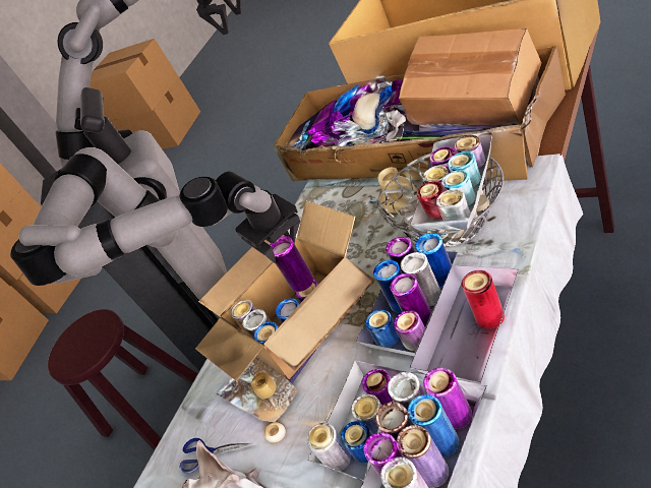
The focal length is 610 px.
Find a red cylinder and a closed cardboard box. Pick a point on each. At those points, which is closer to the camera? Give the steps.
Red cylinder: pixel (484, 306), depth ≈ 107.0 cm
Closed cardboard box: pixel (434, 94), depth ≈ 137.4 cm
Comparison: 107.0 < 137.4
Answer: red cylinder
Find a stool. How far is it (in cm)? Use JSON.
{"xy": [66, 368], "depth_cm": 218.1}
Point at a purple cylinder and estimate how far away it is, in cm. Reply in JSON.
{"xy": [289, 263], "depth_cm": 114.4}
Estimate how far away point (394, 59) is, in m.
1.580
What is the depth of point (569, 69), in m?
1.432
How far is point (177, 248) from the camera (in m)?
1.403
